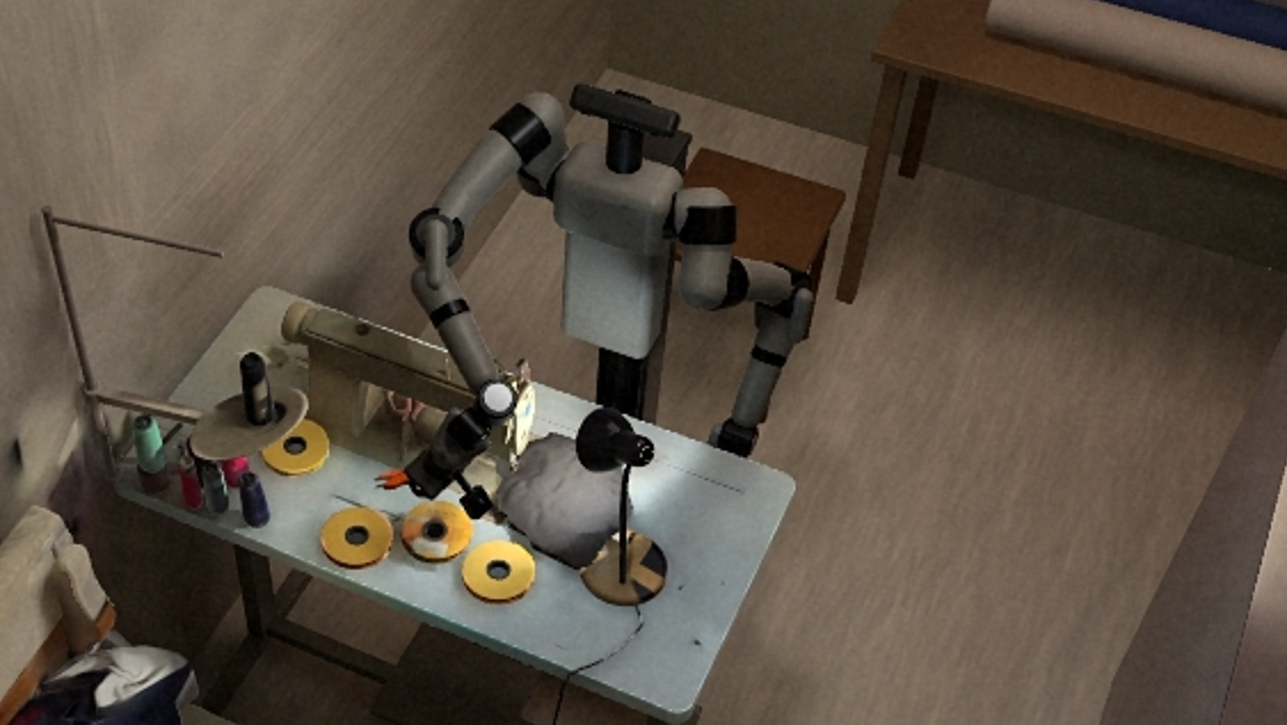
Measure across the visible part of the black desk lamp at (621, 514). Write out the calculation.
Real span ≈ 31.7 cm
Edges: (620, 414), (623, 605)
Span in the image = sqrt((623 - 620)^2 + (605 - 414)^2) = 191 px
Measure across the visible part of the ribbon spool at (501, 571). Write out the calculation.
Real span ≈ 12.1 cm
Edges: (461, 571), (534, 571)
Span in the image = 534 - 461 = 73 px
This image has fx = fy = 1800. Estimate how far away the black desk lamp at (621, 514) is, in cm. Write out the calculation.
Depth = focal length * real span / span in the image = 1800 * 31.7 / 191 = 298.7 cm
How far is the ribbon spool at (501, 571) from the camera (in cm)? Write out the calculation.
Depth = focal length * real span / span in the image = 1800 * 12.1 / 73 = 298.4 cm
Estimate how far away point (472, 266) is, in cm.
462.7
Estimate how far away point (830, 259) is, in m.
4.637
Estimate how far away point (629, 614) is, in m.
2.975
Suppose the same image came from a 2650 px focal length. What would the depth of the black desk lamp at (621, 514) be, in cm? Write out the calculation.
Depth = focal length * real span / span in the image = 2650 * 31.7 / 191 = 439.8 cm
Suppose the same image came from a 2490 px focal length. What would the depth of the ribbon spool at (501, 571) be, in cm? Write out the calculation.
Depth = focal length * real span / span in the image = 2490 * 12.1 / 73 = 412.7 cm
